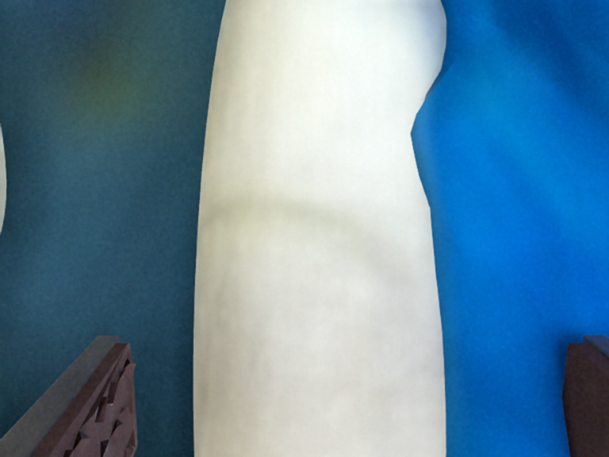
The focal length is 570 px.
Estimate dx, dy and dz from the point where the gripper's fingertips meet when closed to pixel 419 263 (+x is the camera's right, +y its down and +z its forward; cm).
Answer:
(1.3, -2.1, 0.5)

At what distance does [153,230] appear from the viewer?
147 millimetres

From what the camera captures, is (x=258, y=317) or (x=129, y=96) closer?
(x=258, y=317)

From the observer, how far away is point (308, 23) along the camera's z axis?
0.113 m

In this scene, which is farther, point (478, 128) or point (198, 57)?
point (198, 57)

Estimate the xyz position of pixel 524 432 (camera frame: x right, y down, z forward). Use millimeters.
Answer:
(36, 33, 92)

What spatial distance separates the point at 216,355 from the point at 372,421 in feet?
0.100

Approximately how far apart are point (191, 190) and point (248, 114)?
46mm

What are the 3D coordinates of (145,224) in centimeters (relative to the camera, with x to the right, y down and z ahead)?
(-4.2, -0.1, 14.9)

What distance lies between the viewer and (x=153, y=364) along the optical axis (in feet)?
0.440

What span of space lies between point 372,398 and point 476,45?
7.6 centimetres

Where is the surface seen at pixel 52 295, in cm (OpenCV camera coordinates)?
(-6.4, 1.7, 14.4)

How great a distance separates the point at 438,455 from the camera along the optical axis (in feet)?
0.303

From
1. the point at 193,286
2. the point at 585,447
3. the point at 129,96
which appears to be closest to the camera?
the point at 585,447

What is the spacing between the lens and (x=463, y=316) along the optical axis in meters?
0.099

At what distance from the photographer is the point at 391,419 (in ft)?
0.299

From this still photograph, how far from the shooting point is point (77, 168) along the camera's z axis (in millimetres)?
159

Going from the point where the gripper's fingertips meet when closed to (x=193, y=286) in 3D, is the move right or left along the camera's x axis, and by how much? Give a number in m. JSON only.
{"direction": "left", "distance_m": 0.035}

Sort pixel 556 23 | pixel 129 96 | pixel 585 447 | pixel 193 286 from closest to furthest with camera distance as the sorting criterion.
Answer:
pixel 585 447, pixel 556 23, pixel 193 286, pixel 129 96

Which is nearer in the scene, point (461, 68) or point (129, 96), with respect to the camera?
point (461, 68)

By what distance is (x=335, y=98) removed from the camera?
10.7cm

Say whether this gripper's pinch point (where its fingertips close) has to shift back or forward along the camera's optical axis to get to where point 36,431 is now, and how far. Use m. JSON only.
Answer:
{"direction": "back", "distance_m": 0.028}

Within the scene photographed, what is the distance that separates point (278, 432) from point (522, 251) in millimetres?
53

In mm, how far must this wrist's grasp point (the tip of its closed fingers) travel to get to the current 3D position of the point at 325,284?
19

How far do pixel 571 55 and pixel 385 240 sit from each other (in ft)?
0.168

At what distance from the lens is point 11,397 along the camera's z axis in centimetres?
13.3

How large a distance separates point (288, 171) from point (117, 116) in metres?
0.082
